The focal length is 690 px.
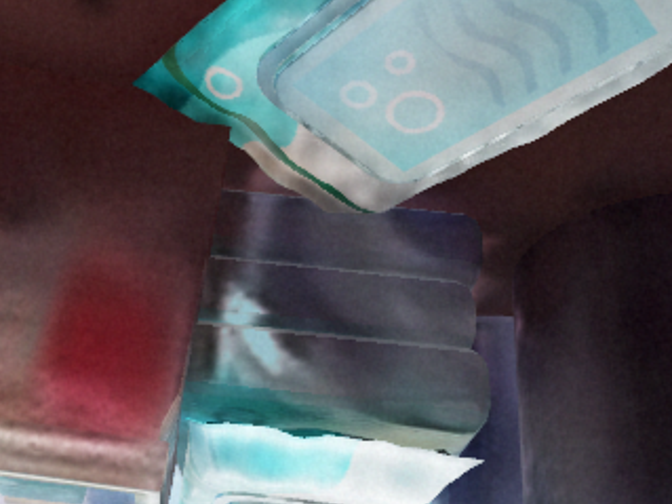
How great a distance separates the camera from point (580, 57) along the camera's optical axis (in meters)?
0.172

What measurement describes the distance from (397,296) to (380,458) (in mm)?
55

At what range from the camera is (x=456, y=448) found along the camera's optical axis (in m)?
0.239

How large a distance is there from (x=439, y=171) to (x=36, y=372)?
0.130 metres

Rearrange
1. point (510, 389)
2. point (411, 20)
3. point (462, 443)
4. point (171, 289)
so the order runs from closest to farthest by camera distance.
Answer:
point (411, 20) → point (171, 289) → point (462, 443) → point (510, 389)

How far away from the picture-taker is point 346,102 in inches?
7.43

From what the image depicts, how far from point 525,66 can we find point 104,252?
12.1 cm

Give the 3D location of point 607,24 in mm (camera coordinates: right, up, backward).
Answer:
(62, 52, -164)

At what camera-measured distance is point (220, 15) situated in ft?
0.598

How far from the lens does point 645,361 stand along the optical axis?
21.9 cm

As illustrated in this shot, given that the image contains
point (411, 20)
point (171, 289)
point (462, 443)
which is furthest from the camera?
point (462, 443)

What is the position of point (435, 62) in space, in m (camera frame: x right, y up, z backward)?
(0.024, 0.047, -0.176)

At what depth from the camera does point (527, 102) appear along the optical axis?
0.185m

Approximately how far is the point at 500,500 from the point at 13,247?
0.205 metres

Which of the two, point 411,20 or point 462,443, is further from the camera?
point 462,443

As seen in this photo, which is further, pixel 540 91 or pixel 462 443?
pixel 462 443

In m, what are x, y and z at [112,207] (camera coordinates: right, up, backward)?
(-0.065, 0.013, -0.197)

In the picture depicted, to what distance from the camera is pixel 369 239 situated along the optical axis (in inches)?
9.80

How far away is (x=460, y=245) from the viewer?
0.823ft

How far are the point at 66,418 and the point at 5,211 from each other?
62 millimetres

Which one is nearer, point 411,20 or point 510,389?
point 411,20

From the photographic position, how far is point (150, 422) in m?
0.170

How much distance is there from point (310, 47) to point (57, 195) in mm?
83
